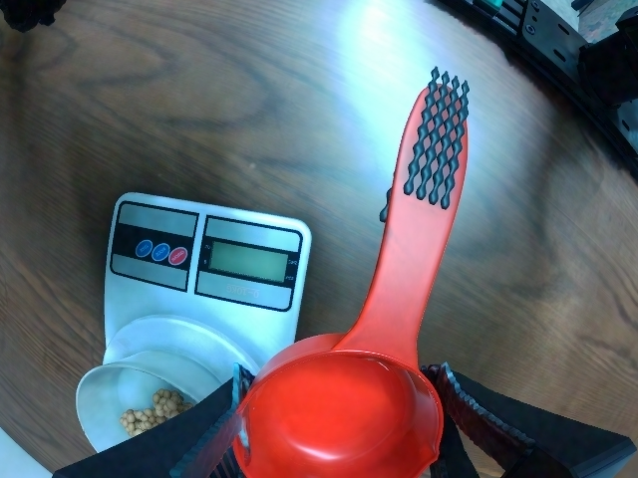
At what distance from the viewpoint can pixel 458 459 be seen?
76 millimetres

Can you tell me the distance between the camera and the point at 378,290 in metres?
0.079

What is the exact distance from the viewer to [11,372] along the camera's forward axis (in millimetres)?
228

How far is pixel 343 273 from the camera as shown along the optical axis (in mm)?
224

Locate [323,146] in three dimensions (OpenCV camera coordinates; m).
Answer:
(0.003, -0.066, 0.216)

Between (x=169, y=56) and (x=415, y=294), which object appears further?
(x=169, y=56)

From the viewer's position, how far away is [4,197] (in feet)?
0.687

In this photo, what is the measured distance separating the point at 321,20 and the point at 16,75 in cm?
35.0

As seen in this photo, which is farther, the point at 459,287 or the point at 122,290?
the point at 459,287

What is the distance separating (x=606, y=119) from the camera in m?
0.194

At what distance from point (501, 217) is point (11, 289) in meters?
0.496

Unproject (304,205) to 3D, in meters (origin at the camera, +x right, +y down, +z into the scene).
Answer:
(-0.010, -0.024, 0.219)

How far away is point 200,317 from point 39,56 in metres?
0.338

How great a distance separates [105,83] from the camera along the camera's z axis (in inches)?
8.04

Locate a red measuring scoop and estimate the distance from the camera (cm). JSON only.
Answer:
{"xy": [355, 390], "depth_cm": 10.6}

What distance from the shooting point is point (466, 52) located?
21.0 cm

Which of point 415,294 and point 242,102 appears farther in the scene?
point 242,102

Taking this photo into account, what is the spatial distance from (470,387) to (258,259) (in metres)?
0.159
